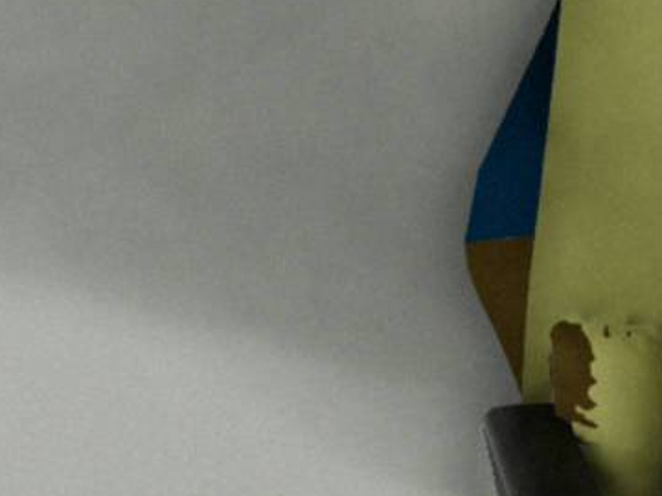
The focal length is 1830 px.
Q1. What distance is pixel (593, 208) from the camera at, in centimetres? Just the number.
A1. 16.3

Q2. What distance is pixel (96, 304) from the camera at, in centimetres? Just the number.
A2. 17.5

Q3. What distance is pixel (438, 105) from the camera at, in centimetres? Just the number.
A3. 17.0

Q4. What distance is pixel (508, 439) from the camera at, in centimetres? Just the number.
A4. 15.8

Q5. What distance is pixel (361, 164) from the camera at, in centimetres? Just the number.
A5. 17.1

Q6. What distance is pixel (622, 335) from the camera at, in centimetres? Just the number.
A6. 16.3

